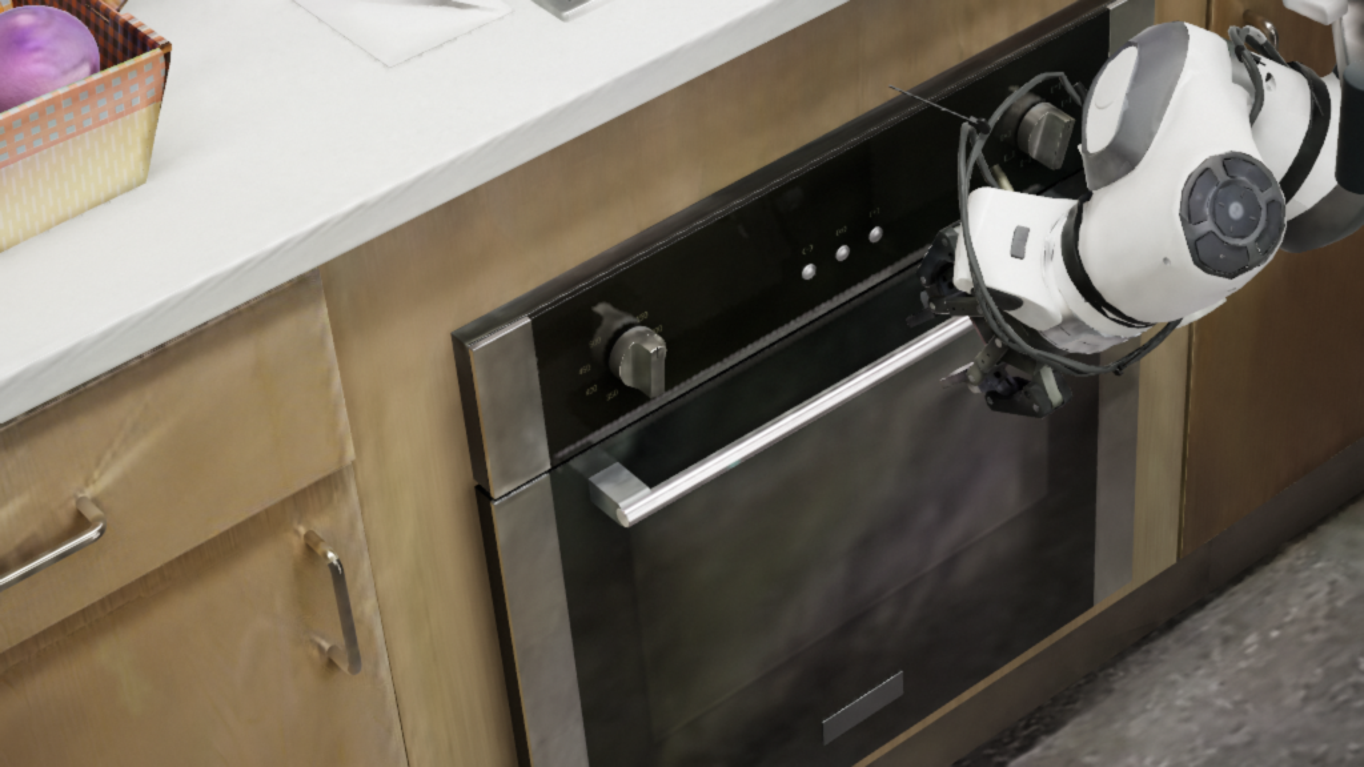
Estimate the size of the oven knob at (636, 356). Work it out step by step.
Physical span ≈ 4.1 cm
Endpoints: (635, 388), (637, 325)
Apparent span = √((637 - 635)² + (388 - 325)²) = 63 px
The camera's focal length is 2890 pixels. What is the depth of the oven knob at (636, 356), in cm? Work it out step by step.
Depth = focal length · physical span / apparent span = 2890 · 4.1 / 63 = 188.1 cm
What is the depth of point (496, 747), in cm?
201.6
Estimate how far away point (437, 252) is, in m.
1.751
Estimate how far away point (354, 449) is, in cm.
178.7
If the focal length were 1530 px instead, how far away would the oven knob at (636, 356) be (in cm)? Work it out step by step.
Depth = focal length · physical span / apparent span = 1530 · 4.1 / 63 = 99.6 cm
